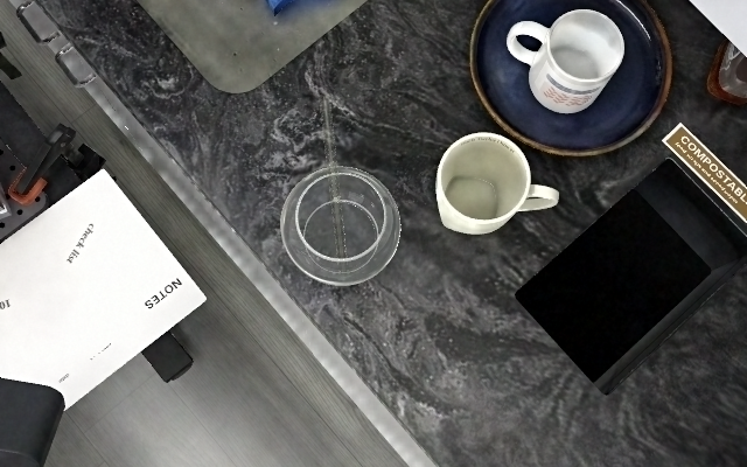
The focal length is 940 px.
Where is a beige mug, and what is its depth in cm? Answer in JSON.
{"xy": [500, 174], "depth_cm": 94.6}
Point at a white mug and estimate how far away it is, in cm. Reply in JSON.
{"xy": [571, 62], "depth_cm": 106.1}
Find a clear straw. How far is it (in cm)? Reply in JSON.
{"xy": [326, 110], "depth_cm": 88.8}
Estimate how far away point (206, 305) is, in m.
1.88
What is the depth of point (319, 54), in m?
1.07
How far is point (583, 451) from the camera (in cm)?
98.7
